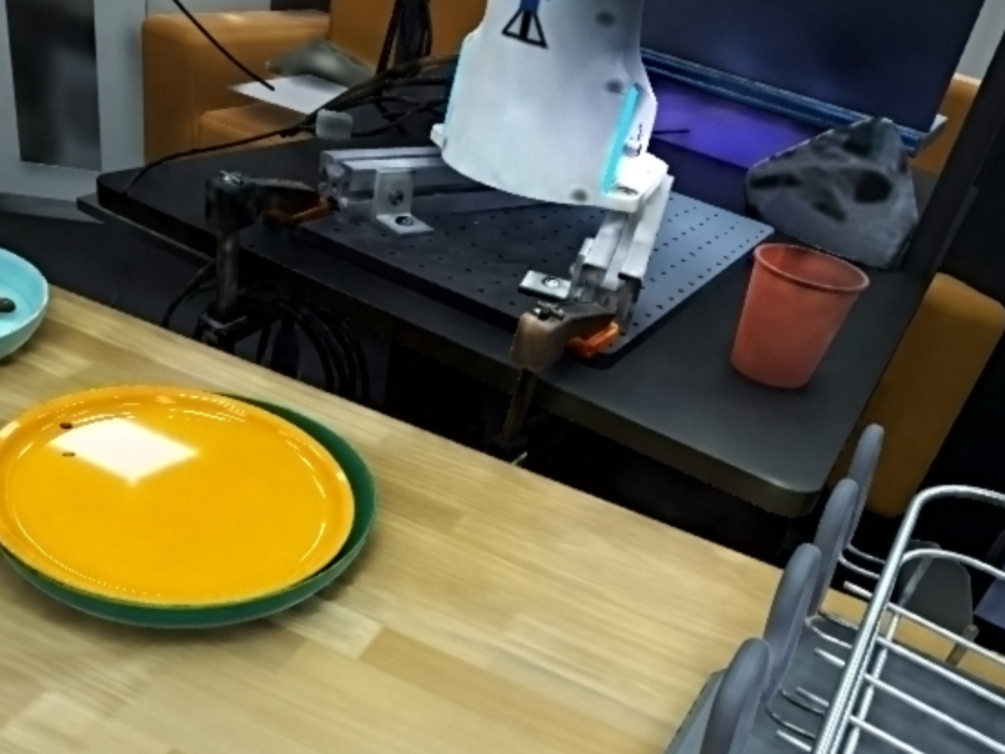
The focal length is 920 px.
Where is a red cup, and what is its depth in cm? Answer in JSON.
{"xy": [805, 291], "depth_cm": 60.3}
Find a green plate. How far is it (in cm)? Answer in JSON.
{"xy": [368, 493], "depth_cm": 49.8}
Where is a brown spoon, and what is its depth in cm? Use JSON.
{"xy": [2, 304], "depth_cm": 59.5}
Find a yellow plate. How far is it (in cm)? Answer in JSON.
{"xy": [60, 469], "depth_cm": 45.7}
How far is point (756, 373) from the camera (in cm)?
65.0
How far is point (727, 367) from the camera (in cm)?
66.7
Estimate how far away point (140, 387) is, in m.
0.52
